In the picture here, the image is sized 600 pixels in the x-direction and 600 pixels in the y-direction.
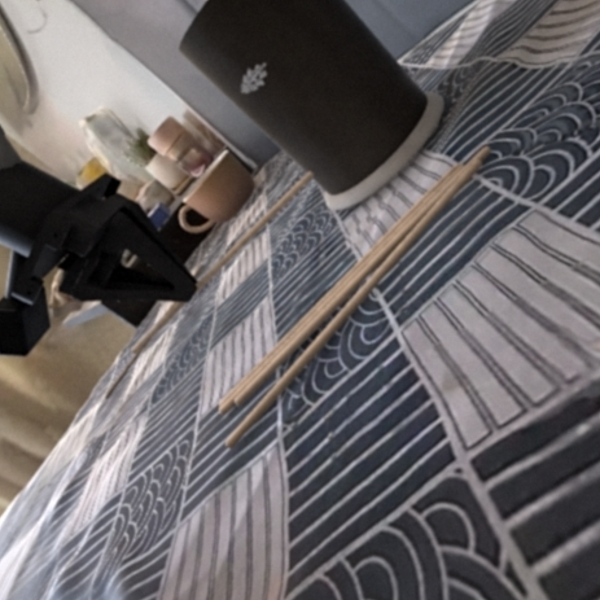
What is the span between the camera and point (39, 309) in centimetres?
36.4

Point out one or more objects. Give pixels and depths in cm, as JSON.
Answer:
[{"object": "brown mug", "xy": [224, 191], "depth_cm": 66.4}, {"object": "pink cylindrical container", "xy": [179, 139], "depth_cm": 78.1}, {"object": "beige chopstick", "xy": [240, 242], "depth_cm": 33.4}, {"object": "black cylindrical container", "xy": [314, 42], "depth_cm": 28.0}]

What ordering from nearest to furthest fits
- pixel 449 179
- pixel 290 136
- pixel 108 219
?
pixel 449 179, pixel 108 219, pixel 290 136

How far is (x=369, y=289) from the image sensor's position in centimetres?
24.5

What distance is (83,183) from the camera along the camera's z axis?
1059 mm

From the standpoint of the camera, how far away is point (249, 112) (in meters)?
0.324

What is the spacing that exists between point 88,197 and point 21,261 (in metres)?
0.072

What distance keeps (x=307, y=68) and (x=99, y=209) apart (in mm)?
166

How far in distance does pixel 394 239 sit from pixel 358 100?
110mm

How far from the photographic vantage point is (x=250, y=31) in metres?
0.274

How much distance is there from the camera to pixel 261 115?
1.045ft

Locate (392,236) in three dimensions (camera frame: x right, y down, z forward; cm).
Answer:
(5.1, -3.7, 25.6)

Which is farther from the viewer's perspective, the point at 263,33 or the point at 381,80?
the point at 381,80

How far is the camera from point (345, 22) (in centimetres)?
28.8

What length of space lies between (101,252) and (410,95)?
23.9 cm

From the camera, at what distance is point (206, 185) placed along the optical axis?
0.655 meters

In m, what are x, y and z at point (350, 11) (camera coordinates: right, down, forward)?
(0.035, -0.197, 0.297)

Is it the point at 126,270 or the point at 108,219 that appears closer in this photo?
the point at 108,219
